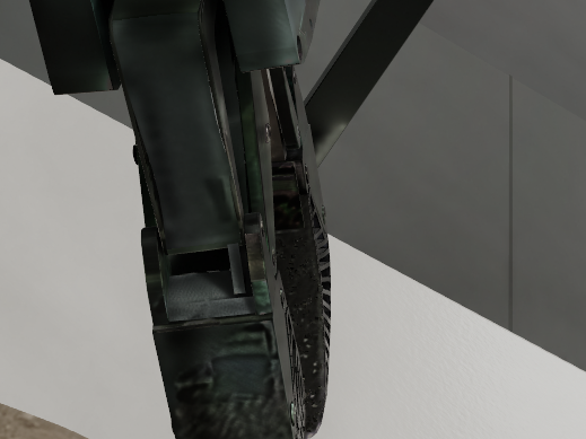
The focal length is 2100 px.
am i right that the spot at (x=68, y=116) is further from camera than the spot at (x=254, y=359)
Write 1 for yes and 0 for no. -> 1
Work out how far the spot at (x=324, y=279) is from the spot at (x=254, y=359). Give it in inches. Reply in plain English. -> Straight-line distance, the spot at (x=324, y=279) to the spot at (x=254, y=359): 3.5 inches.
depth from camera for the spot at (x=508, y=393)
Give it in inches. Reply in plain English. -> From the viewpoint of this photo, the spot at (x=508, y=393) is 29.0 inches away.
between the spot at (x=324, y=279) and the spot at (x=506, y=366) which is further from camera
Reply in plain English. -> As for the spot at (x=324, y=279) and the spot at (x=506, y=366), the farther away is the spot at (x=506, y=366).
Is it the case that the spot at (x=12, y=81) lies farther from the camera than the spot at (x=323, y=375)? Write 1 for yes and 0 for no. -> 1
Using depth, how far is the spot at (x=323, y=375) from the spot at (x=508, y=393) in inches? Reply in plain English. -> As the crow flies, the spot at (x=323, y=375) to the spot at (x=508, y=393) is 8.2 inches.
